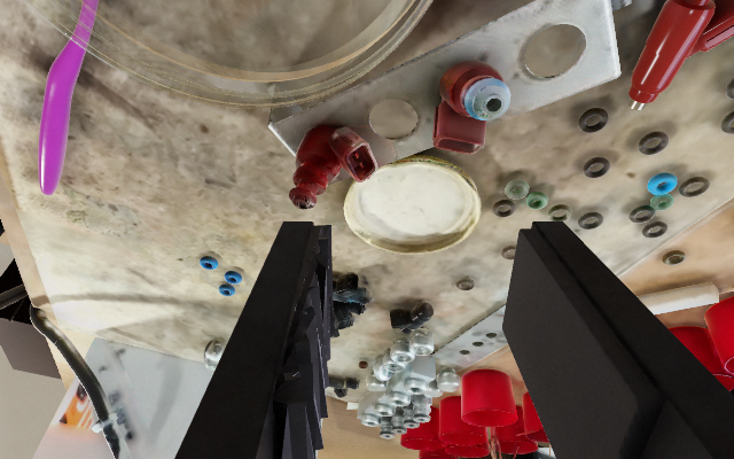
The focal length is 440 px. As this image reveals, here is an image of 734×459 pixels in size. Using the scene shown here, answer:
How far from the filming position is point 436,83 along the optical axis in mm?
159

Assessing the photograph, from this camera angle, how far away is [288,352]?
58mm

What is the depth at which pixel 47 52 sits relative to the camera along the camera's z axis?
0.698 feet

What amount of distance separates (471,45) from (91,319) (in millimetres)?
455

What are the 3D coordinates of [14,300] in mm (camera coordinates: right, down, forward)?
(-320, 64, 397)

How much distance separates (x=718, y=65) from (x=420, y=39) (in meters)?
0.131

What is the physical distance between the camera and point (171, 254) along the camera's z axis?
1.112 ft

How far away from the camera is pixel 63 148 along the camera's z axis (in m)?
0.247

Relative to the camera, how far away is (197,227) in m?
0.311

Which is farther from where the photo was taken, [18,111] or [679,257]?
[679,257]

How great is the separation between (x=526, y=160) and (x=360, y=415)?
40.5cm

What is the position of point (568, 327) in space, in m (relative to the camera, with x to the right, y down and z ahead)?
(0.032, 0.016, 0.069)

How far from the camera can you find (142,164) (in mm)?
267

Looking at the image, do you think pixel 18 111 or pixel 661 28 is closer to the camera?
pixel 661 28

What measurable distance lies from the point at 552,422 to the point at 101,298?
1.416 ft

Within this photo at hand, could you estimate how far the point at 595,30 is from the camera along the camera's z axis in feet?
0.460

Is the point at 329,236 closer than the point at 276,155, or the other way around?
the point at 329,236

